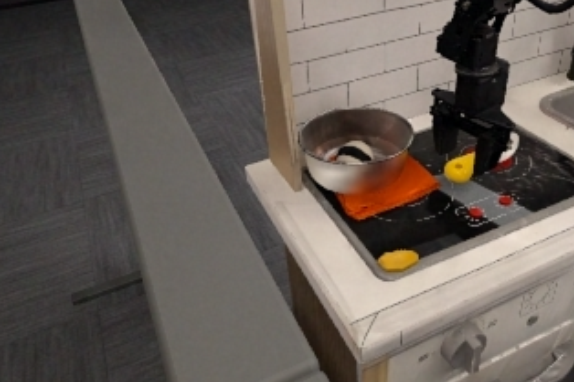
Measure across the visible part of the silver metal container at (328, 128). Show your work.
Actual size ≈ 10.1 cm
Edge pixels: (303, 150), (407, 150)
Size in pixels = 407 - 303 = 104 px
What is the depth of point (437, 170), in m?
0.568
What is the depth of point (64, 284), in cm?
135.1
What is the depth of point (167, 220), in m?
0.222
